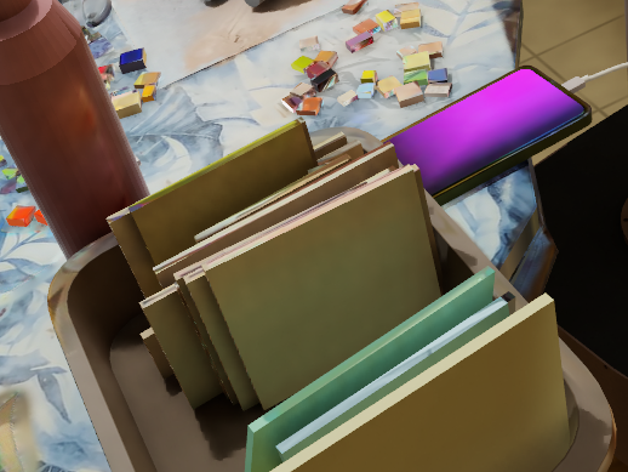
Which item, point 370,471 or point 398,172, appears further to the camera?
point 398,172

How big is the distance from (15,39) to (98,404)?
0.225 metres

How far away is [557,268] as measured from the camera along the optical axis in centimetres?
149.3

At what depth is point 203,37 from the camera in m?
1.022

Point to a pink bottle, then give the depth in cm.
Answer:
(70, 158), 72.0 cm

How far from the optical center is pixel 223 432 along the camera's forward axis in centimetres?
68.4

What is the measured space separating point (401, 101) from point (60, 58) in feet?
0.977

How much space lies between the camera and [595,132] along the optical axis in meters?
1.666

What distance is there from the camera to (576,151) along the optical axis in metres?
1.648

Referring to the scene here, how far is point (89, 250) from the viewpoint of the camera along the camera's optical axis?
752 mm

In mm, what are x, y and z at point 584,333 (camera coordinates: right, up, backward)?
(339, -121, -1407)

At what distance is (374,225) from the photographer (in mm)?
639

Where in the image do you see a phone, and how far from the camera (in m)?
(506, 128), 0.821 m

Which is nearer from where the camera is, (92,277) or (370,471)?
(370,471)

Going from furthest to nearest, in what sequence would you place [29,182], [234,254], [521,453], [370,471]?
1. [29,182]
2. [234,254]
3. [521,453]
4. [370,471]

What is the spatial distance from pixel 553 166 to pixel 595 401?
109.6 centimetres

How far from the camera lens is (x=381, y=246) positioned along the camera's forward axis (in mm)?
651

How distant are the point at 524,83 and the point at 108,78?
0.378 meters

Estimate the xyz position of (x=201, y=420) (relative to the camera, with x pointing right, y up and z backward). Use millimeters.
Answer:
(-70, -116, -695)
